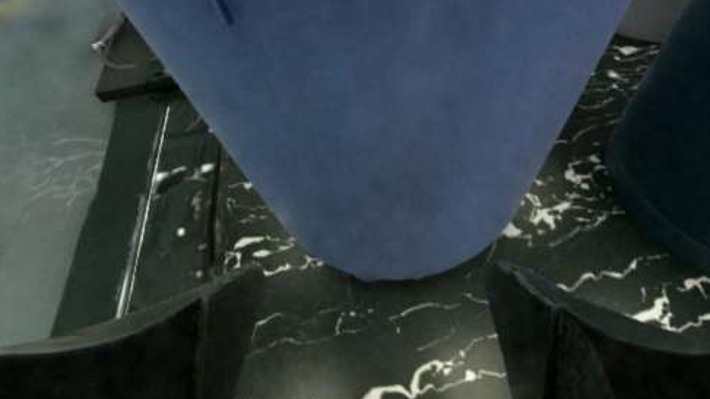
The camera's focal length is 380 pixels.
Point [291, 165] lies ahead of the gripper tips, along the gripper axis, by 4 centimeters.
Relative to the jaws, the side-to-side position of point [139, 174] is 25 centimeters to the left.
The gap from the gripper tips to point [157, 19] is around 10 centimeters.
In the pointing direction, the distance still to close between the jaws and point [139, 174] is 20 centimeters.
